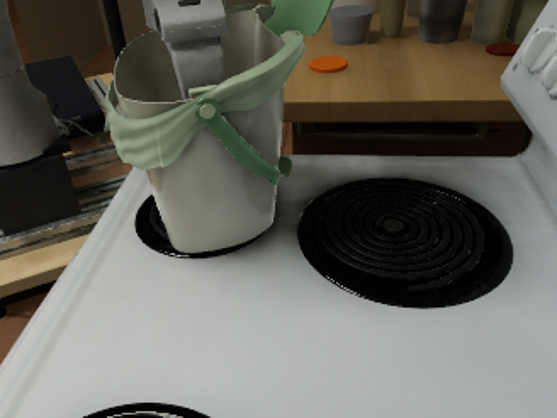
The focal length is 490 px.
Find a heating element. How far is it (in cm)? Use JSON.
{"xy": [388, 194], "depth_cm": 66.0}
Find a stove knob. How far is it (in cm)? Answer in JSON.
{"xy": [537, 51], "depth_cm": 56.4}
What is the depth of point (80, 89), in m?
1.30
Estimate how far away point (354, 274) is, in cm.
58.8
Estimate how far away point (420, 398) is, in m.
0.42
